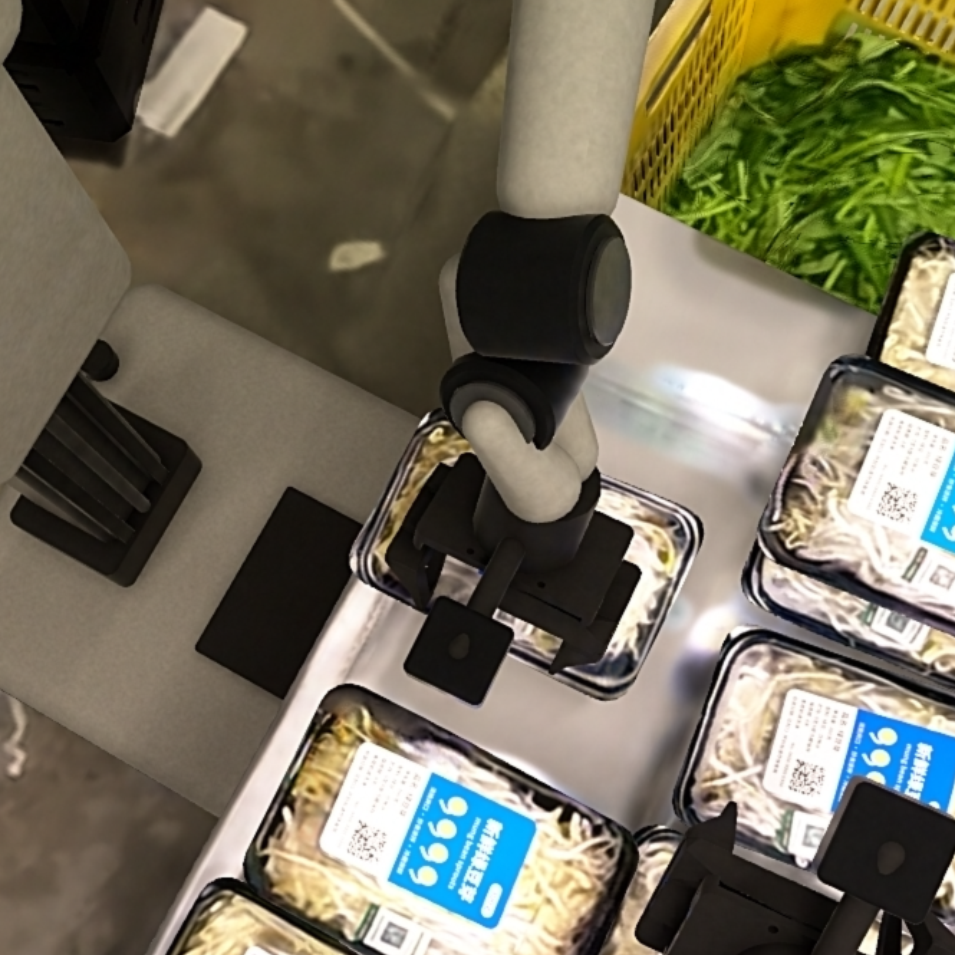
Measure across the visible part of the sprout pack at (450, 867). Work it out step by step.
True size ≈ 18.5 cm
Edges: (283, 777), (600, 949)
Size in the image = √((600 - 283)² + (949 - 777)²) = 361 px
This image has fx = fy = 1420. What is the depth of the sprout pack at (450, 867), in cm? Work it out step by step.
Distance from the camera = focal length · true size / size in the image = 1420 · 18.5 / 361 = 72.8 cm
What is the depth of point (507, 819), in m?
0.731
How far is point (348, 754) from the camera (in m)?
0.747
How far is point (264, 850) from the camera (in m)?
0.748
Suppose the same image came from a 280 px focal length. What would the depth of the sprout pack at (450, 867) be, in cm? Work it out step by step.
Distance from the camera = focal length · true size / size in the image = 280 · 18.5 / 361 = 14.3 cm
